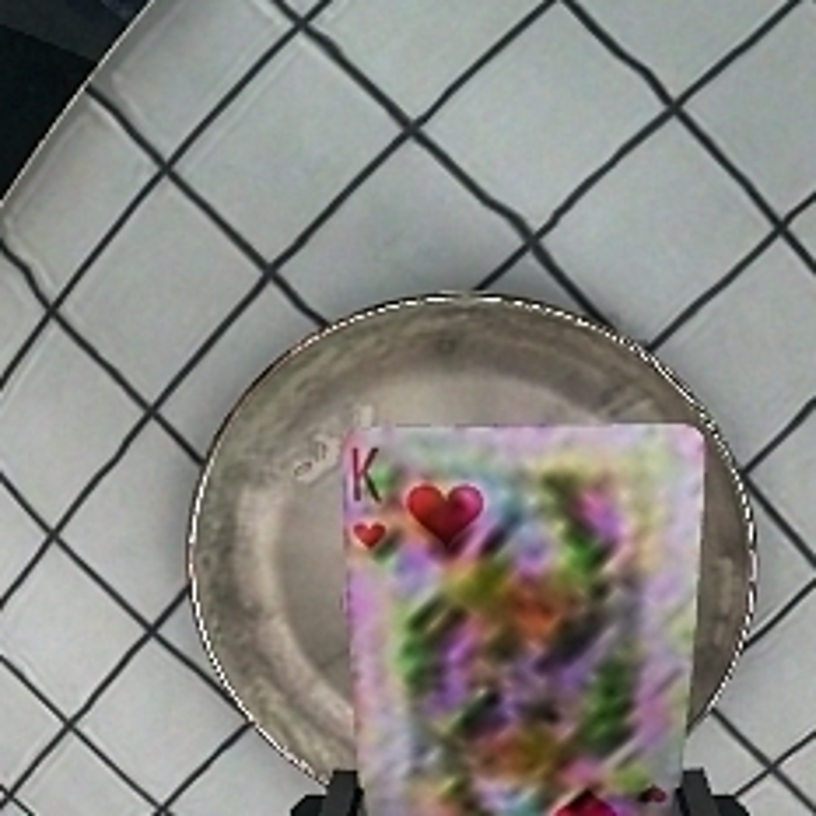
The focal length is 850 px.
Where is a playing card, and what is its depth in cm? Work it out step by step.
Position in the image: (467, 733)
Edges: (351, 646), (693, 646)
Apparent size = 693 - 351 = 342 px
Physical size ~ 5.6 cm
Distance from the camera = focal length * physical size / apparent size = 850 * 5.6 / 342 = 13.9 cm
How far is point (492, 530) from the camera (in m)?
0.130
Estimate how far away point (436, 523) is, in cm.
12.9
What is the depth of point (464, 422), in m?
0.198
